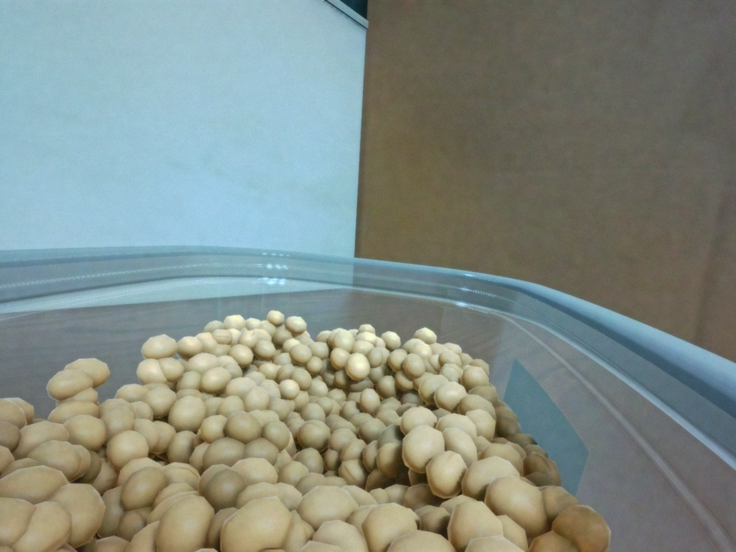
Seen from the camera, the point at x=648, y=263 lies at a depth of 16.4 in.
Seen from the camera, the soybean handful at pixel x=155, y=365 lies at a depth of 4.1 in.
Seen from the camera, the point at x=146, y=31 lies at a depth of 14.7 in.
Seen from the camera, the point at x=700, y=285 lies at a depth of 15.5 in.
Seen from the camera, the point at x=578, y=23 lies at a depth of 17.1 in.
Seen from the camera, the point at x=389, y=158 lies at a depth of 23.1 in.
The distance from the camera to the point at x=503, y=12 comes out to 18.8 in.
